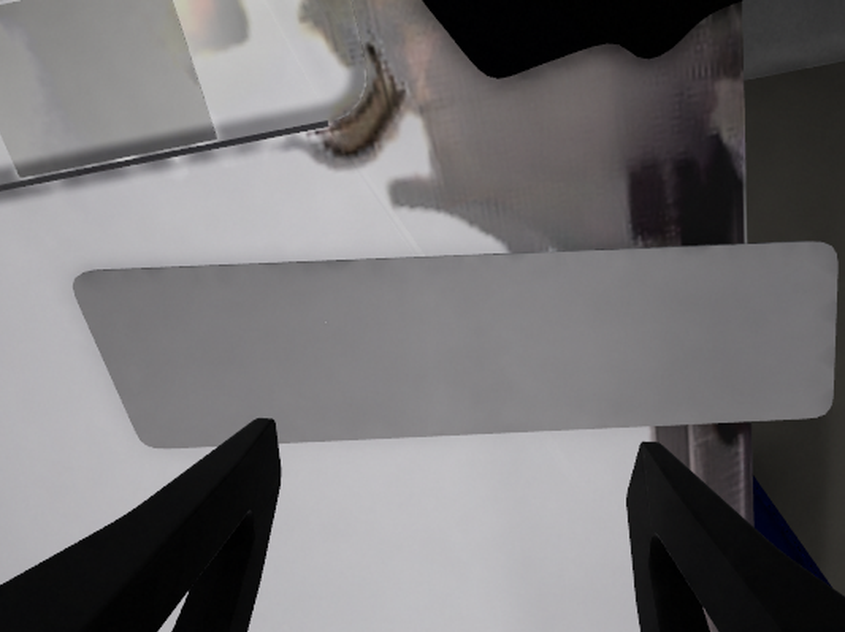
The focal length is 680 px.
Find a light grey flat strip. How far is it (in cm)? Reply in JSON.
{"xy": [653, 368], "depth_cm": 27.0}
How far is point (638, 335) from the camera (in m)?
0.26
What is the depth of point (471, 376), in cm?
26.8
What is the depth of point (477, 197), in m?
0.24
